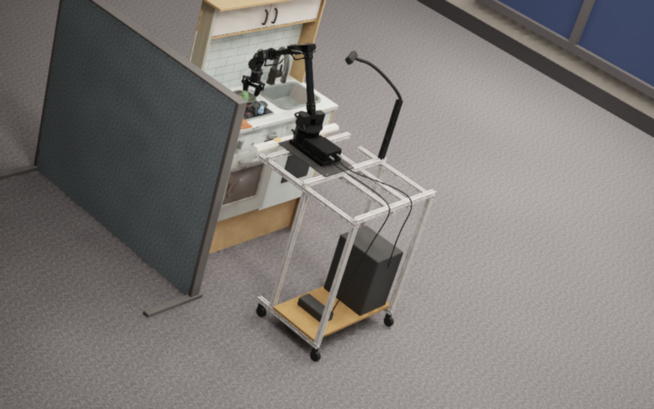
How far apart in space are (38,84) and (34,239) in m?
1.314

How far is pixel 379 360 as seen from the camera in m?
4.681

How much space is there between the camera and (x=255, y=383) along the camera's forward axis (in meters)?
4.375

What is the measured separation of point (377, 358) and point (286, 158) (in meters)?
0.895

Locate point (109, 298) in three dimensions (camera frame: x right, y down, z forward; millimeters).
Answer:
(-819, 355, 4572)

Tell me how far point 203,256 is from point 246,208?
0.394m

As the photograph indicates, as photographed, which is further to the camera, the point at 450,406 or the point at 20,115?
the point at 20,115

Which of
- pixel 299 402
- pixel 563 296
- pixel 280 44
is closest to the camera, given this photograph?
pixel 299 402

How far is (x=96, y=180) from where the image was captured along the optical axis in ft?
16.131

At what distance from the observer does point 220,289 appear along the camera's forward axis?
189.22 inches

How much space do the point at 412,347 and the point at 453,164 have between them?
1.669 m

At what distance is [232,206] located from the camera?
483.3cm

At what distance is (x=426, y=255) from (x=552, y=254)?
69.5 centimetres

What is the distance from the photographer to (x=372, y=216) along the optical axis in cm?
431.1

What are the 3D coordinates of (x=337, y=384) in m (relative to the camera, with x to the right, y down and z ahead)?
(0.039, 0.665, 4.490)

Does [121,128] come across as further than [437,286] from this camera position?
No

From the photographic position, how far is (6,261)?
460.3 cm

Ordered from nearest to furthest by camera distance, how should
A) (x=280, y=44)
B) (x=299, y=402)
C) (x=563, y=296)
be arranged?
(x=299, y=402) → (x=280, y=44) → (x=563, y=296)

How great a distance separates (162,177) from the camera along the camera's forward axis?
182.29 inches

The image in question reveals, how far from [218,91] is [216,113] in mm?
87

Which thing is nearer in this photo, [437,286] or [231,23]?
[231,23]

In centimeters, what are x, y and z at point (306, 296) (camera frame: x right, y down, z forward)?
(-8.0, 35.5, 469.8)

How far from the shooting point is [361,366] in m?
4.619
